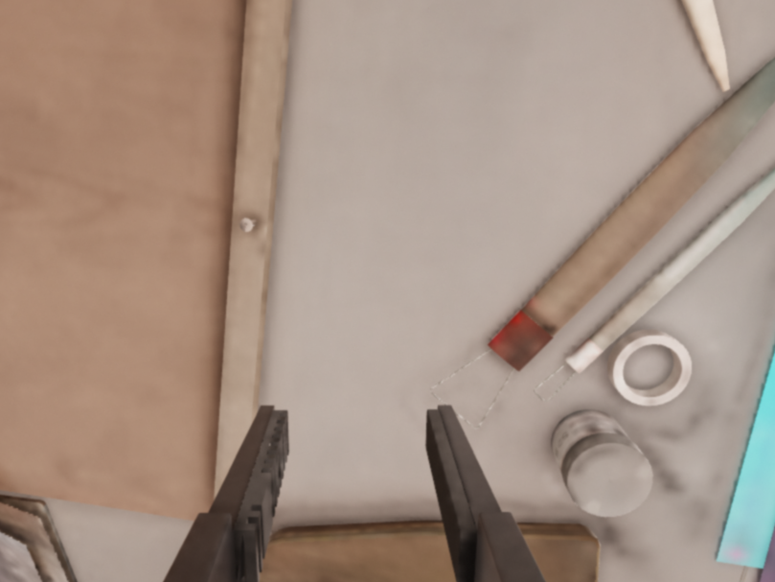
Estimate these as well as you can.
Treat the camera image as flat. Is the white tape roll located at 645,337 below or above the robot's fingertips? The white tape roll located at 645,337 appears above the robot's fingertips in the camera image.
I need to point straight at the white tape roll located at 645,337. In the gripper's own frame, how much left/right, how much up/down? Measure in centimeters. Shift 17.3 centimeters to the right and 3.6 centimeters down.
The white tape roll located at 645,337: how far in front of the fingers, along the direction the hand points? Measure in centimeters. 20.0 centimeters or so.
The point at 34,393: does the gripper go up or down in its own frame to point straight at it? In the gripper's own frame, pointing straight at the point at 34,393 requires the gripper to move down.
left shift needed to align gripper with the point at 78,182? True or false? true
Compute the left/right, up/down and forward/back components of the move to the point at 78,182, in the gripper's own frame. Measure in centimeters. The TCP reaches the point at 78,182 after a tool-frame translation of 17.7 centimeters to the left, 5.2 centimeters up and 24.6 centimeters forward.
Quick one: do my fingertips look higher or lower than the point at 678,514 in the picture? In the picture, the fingertips appear higher than the point at 678,514.
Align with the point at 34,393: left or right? The answer is left.
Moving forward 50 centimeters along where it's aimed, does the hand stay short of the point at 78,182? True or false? false
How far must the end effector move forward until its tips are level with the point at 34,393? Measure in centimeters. About 25.0 centimeters, forward only.
